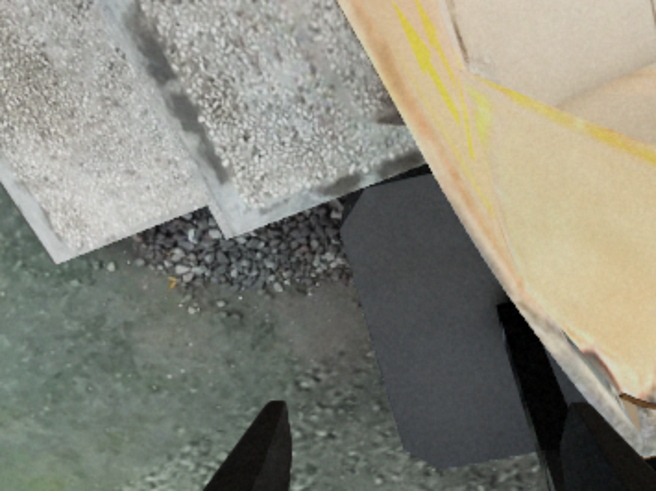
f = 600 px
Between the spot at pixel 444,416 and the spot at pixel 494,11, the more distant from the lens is the spot at pixel 444,416.
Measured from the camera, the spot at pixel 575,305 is 18.8 centimeters away.
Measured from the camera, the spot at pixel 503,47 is 40.6 centimeters away.
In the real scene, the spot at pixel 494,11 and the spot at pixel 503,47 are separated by 2.5 centimeters, point to point.
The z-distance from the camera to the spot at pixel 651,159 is 24.5 centimeters.
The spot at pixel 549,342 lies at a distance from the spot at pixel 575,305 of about 2.0 centimeters.
